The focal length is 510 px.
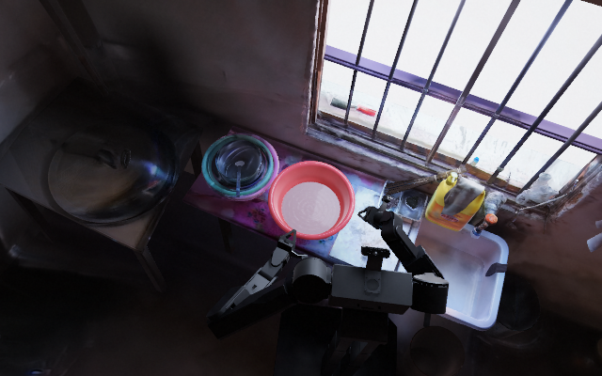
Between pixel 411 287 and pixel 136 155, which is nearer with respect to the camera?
pixel 411 287

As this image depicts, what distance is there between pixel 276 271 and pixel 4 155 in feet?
4.94

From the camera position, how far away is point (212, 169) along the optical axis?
7.502 feet

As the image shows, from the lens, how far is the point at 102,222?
2.28 meters

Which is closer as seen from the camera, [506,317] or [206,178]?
[206,178]

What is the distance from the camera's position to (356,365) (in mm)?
2149

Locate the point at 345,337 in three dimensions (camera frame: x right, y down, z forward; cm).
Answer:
(14.9, 50.0, 168.3)

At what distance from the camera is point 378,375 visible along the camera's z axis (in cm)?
249.9

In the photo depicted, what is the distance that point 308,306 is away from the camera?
264.4cm

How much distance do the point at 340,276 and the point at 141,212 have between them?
1.10 metres

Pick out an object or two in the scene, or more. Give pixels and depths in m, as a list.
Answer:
- enamel basin [273,175]: 2.301 m
- yellow plastic jug [452,222]: 2.288 m
- side table [30,184]: 2.382 m
- dark blue-grey bowl [252,165]: 2.389 m
- bucket [428,345]: 2.768 m
- red plastic basin [310,184]: 2.313 m

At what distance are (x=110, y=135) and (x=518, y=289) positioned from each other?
2.29 m

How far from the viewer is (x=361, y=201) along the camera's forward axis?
2.39 meters

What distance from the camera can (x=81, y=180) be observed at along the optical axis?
230.8 cm

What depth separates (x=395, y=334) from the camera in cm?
259.8

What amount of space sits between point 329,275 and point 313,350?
3.302 ft

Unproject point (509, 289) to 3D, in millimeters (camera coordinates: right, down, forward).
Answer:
(1166, 566, 2828)

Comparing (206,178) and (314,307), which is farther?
(314,307)
